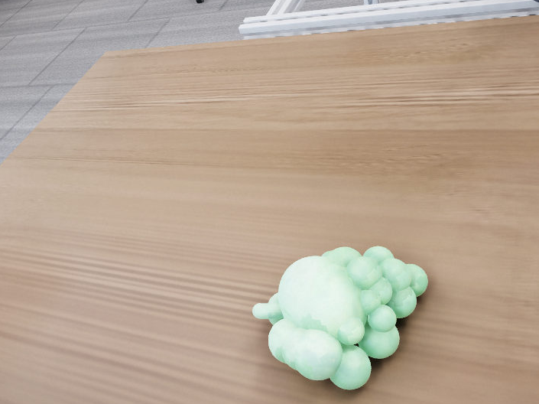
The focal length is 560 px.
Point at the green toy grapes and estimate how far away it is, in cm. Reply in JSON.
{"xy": [368, 293], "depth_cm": 23.7}
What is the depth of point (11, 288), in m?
0.358
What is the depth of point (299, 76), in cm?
43.2
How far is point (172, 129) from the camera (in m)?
0.435
